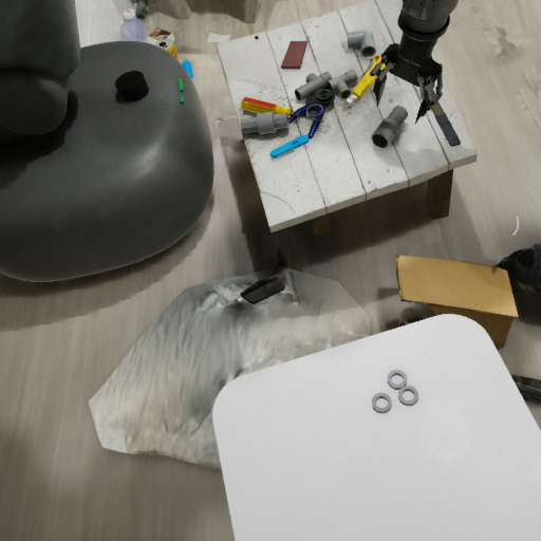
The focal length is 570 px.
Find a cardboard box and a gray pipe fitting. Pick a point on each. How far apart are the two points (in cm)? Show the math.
Cardboard box: pixel (432, 284), depth: about 93.7 cm
Gray pipe fitting: pixel (391, 127), depth: about 98.2 cm
Gap in the image plane: about 27.8 cm
Depth gap = 98.2 - 93.7 = 4.5 cm
Total distance = sqrt(gap in the image plane^2 + depth gap^2) = sqrt(27.8^2 + 4.5^2) = 28.2 cm
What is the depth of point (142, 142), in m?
1.073
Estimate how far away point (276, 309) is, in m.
1.078
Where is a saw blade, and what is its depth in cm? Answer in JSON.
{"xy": [439, 115], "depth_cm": 101.4}
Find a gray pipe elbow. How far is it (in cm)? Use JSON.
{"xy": [364, 35], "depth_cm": 114.4}
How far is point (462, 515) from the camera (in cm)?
66.4
